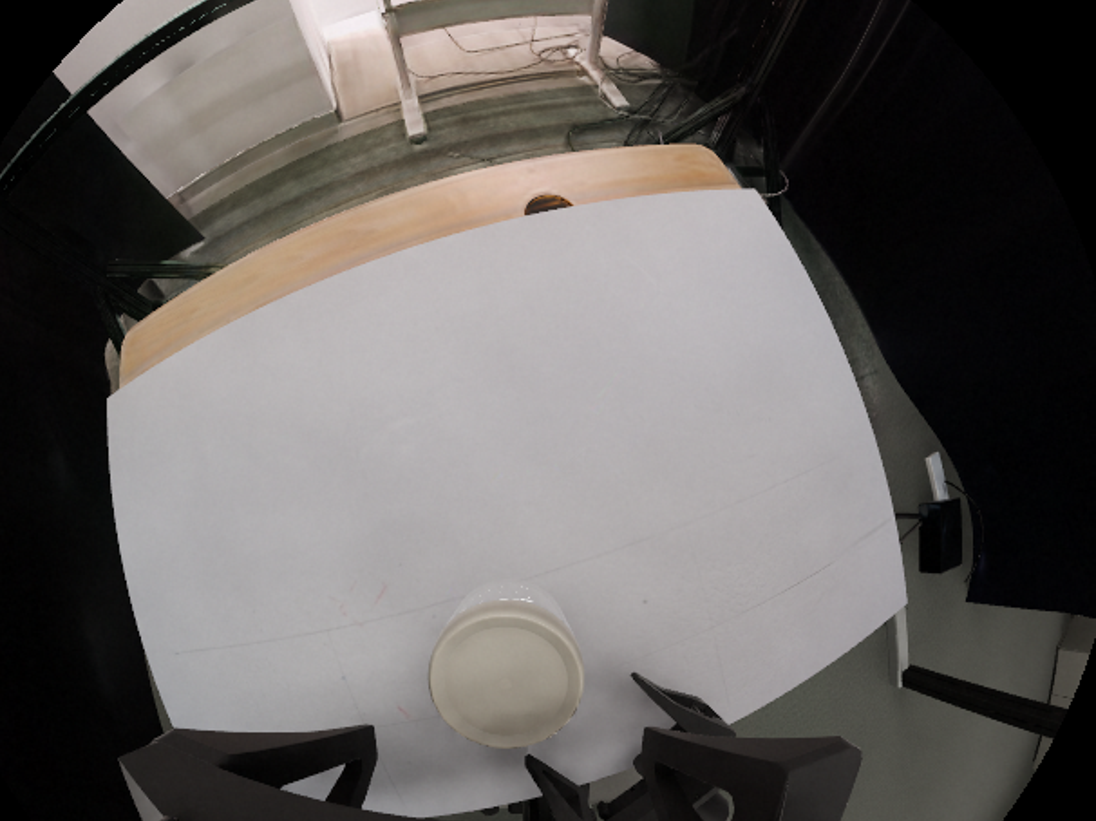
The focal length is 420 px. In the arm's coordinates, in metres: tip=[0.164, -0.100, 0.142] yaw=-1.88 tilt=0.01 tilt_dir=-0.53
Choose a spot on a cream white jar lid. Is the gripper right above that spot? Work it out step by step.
Cream white jar lid: at (521, 666)
Spot straight below the gripper: (511, 669)
Error right in the picture ≈ 0.005 m
Error up in the picture ≈ 0.002 m
Picture right, in the arm's axes = (cos(yaw), sin(yaw)) = (cos(-1.88), sin(-1.88)) = (-0.304, -0.953)
Picture up, in the arm's axes = (-sin(yaw), cos(yaw)) = (0.953, -0.304)
Move = error right × picture right + error up × picture up = 0.005 × (-0.304, -0.953) + 0.002 × (0.953, -0.304) = (0.000, -0.005) m
New position = tip + move = (0.164, -0.100) + (0.000, -0.005) = (0.164, -0.105) m
Distance to move = √(0.000² + (-0.005)²) = 0.005 m
Lined up (within 0.02 m)? 0.005 < 0.02, so yes
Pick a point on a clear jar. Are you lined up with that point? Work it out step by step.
Clear jar: at (505, 595)
Spot straight below the gripper: (511, 669)
Error right in the picture ≈ -0.004 m
Error up in the picture ≈ 0.033 m
Picture right, in the arm's axes = (cos(yaw), sin(yaw)) = (cos(-1.88), sin(-1.88)) = (-0.304, -0.953)
Picture up, in the arm's axes = (-sin(yaw), cos(yaw)) = (0.953, -0.304)
Move = error right × picture right + error up × picture up = -0.004 × (-0.304, -0.953) + 0.033 × (0.953, -0.304) = (0.033, -0.006) m
New position = tip + move = (0.164, -0.100) + (0.033, -0.006) = (0.197, -0.106) m
Distance to move = √(0.033² + (-0.006)²) = 0.034 m
Lined up (within 0.02 m)? 0.034 ≥ 0.02, so no
